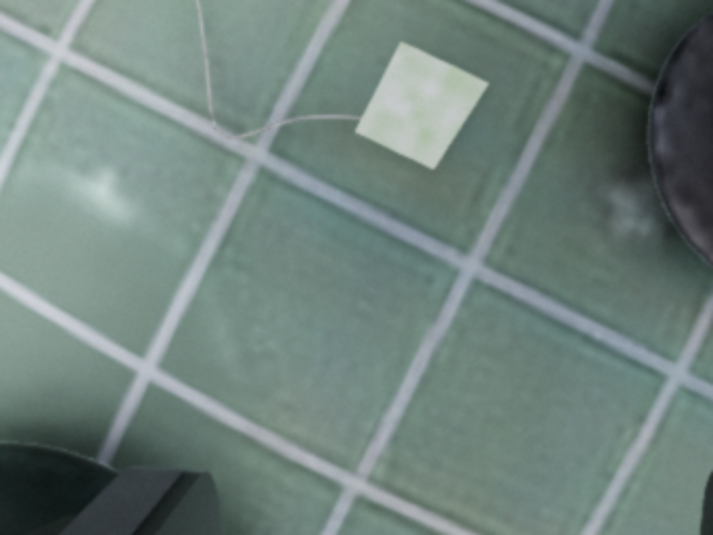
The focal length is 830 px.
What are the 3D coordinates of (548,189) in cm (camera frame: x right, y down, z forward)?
(3.8, -1.6, 16.3)

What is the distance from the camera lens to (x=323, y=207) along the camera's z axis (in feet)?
0.54

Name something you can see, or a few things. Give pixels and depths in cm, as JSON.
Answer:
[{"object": "tea bag tag", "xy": [431, 95], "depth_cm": 16.2}]

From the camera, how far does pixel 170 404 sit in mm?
169

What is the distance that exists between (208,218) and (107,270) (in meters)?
0.02

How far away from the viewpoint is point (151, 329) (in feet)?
0.55

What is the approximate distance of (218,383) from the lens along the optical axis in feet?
0.55

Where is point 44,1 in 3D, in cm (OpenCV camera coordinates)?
(-6.9, -5.7, 16.8)

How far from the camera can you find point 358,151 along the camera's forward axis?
16.5cm

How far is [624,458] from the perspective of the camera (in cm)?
16.4

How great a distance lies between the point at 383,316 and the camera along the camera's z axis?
16.6cm

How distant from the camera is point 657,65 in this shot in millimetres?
160
